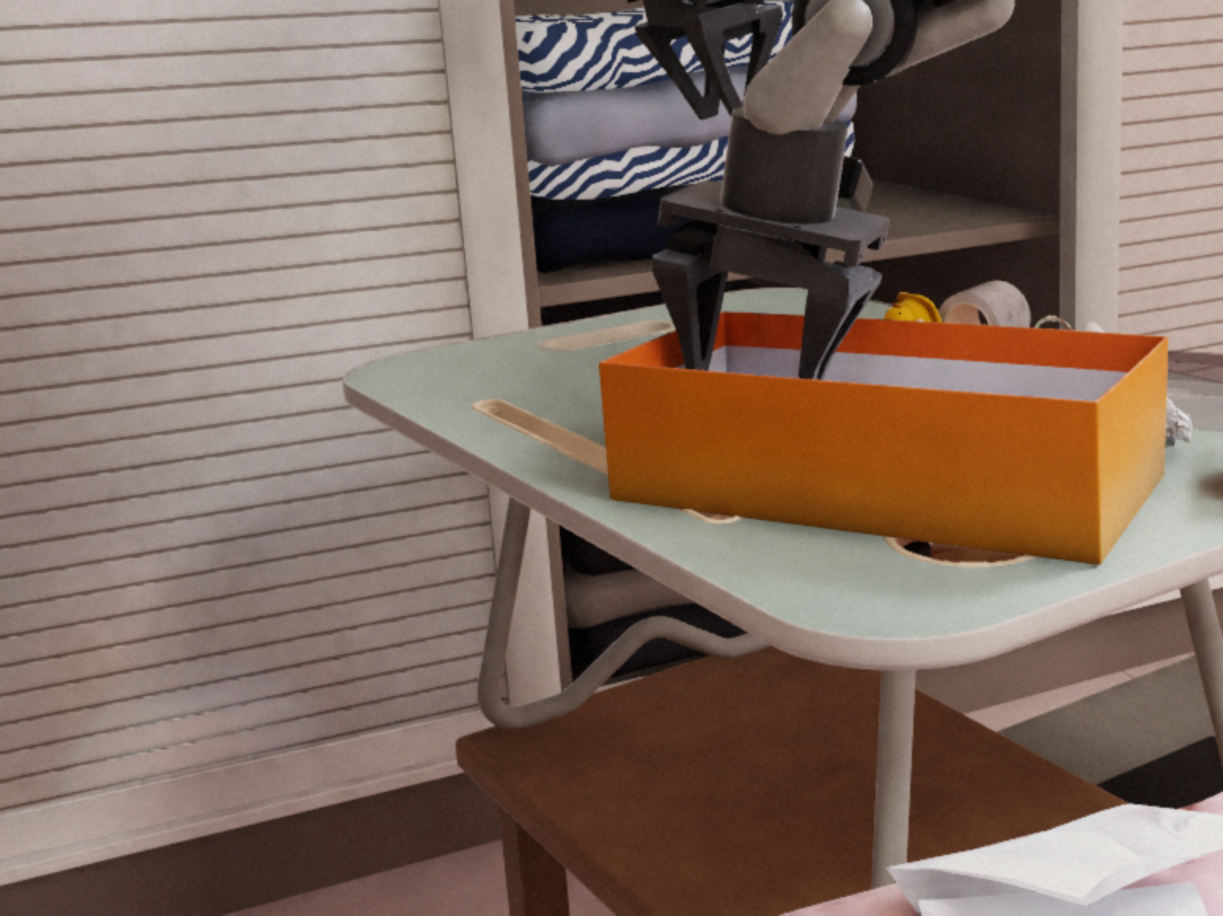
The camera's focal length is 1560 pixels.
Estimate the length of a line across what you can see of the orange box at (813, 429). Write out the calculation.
True span ≈ 26.6 cm
Opposite edges: (603, 416), (1164, 452)
Span in the image = √((1164 − 603)² + (452 − 416)²) = 562 px
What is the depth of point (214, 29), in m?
1.244
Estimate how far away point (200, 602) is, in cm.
134.7
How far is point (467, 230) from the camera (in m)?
1.355
